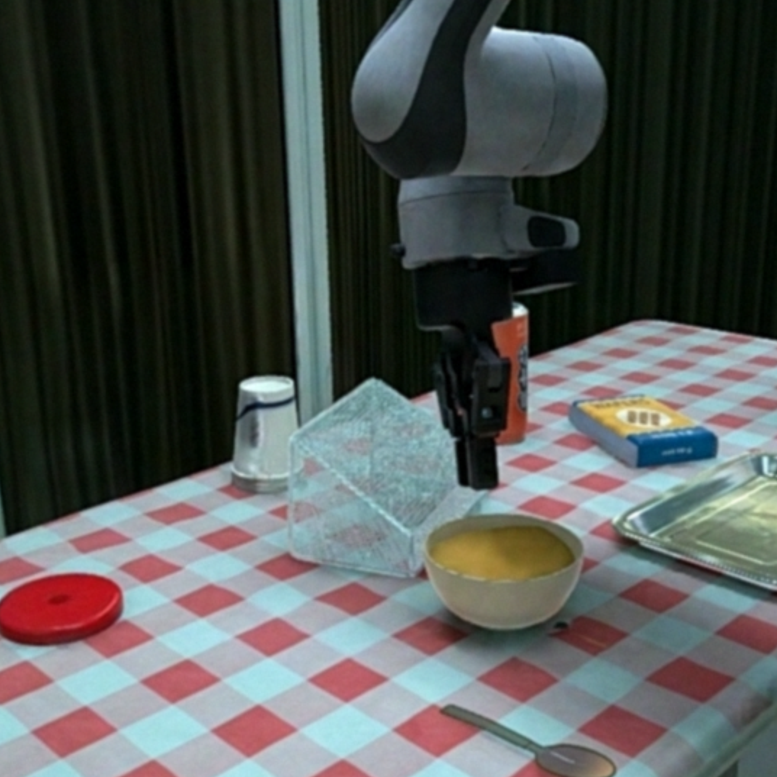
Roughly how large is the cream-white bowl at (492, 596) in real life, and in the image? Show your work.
Actual span ≈ 10.7 cm
Edge pixels: (427, 571), (579, 571)
Span in the image = 579 - 427 = 152 px
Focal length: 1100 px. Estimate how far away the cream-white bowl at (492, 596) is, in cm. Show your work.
Distance from the camera = focal length * actual span / span in the image = 1100 * 10.7 / 152 = 77.4 cm
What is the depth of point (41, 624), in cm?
81.3
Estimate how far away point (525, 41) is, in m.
0.721
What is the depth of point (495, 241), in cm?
80.8
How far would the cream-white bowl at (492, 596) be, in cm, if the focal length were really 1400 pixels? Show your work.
Distance from the camera = focal length * actual span / span in the image = 1400 * 10.7 / 152 = 98.6 cm
